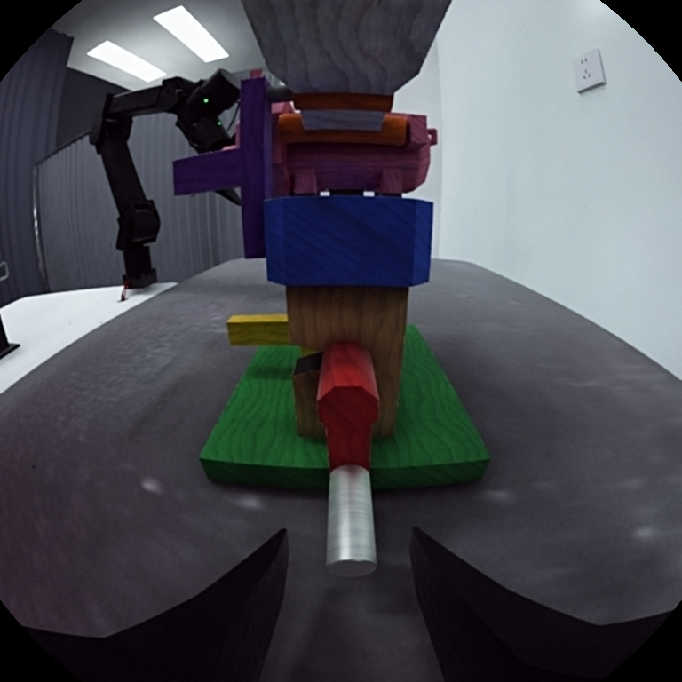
When you look at this picture and think about how far things are from the camera, which would you say is nearer, the blue slotted block at <367, 245> or the crank at <356, 546>? Tell me briefly. The crank.
Estimate the real-world distance between the link at <239, 168> and the point at <587, 366>. Tell me briefly. ~12.4 inches
What is the true 3D distance from the crank at <356, 546> to the yellow wooden lever at <250, 328>? Tell me briefly. Roughly 5.3 inches in a straight line.
Depth estimate for the yellow wooden lever at <250, 328>, please. Answer in a sentence. I'd estimate 6.7 inches.
Please give distance of the point at <88, 164> from the blue slotted block at <367, 245>. Tell me briefly. Around 70.2 inches.
